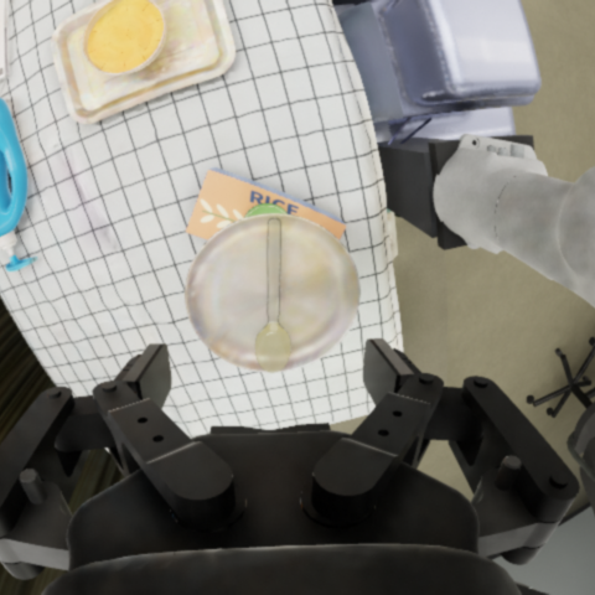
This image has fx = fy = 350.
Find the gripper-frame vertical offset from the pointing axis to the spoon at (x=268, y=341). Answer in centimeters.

The gripper should go 4.6 cm down.

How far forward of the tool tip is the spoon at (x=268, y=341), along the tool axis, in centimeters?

Around 13.2 cm forward.

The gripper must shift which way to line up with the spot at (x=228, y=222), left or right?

That's left.

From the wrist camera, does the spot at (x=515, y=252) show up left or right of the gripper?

Easy: right.

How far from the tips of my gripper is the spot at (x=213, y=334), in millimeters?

It's 144 mm.

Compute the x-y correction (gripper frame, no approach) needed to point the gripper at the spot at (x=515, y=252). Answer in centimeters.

Shift 29.0 cm right and 3.2 cm up.

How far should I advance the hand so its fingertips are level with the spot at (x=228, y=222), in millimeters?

That'd be 324 mm.

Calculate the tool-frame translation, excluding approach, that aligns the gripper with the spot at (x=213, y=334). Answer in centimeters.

Go 4.2 cm left and 3.9 cm down.

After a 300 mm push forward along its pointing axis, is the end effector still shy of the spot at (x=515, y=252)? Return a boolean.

False

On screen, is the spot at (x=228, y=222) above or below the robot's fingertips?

In the picture, the spot at (x=228, y=222) is above the robot's fingertips.

